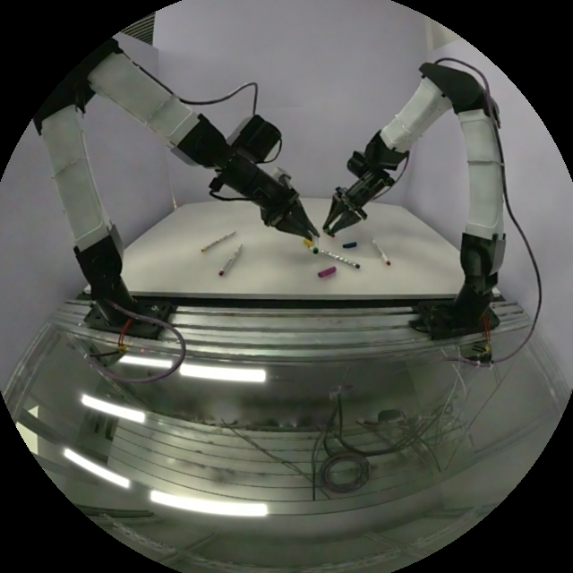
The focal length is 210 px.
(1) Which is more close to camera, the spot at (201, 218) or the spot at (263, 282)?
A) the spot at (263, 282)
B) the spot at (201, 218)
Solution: A
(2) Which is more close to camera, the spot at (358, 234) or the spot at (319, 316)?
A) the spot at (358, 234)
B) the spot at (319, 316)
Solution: B
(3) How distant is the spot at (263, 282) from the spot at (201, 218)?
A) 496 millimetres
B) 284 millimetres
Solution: A
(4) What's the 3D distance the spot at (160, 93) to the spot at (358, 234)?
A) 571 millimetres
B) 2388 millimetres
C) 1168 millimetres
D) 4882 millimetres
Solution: A
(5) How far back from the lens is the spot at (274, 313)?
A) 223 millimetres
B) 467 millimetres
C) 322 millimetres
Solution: C
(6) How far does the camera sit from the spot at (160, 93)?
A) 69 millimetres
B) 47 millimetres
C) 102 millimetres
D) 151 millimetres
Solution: D
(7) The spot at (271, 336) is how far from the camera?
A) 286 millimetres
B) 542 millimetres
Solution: A
